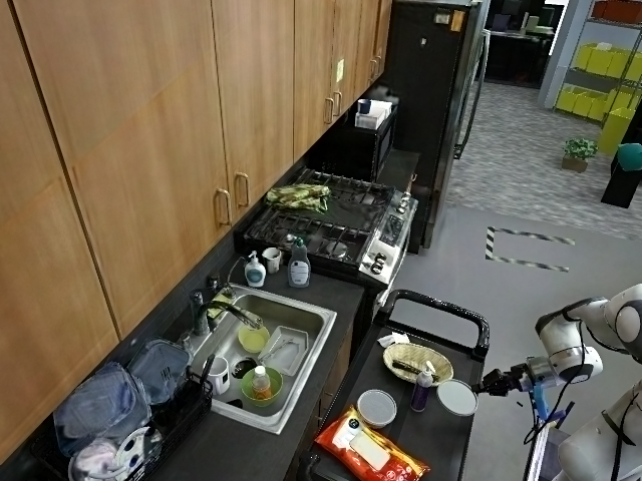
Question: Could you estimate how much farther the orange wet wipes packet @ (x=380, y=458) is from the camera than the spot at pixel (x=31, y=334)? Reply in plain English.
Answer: About 54 centimeters.

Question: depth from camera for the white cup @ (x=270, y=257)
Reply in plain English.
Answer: Its depth is about 190 centimeters.

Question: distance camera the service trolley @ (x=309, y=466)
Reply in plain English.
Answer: Roughly 116 centimeters from the viewpoint.

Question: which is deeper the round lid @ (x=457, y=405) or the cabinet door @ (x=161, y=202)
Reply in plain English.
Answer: The farther one is the round lid.

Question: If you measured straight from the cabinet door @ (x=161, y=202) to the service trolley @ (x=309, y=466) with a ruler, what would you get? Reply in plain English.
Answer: About 78 centimeters apart.

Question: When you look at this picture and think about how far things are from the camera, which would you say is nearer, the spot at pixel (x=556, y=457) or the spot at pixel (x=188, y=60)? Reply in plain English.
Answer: Going with the spot at pixel (x=188, y=60).

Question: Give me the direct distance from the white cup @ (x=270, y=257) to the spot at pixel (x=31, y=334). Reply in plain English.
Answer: 125 centimeters or so.

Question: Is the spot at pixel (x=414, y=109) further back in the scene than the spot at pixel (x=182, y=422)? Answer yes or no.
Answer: Yes.

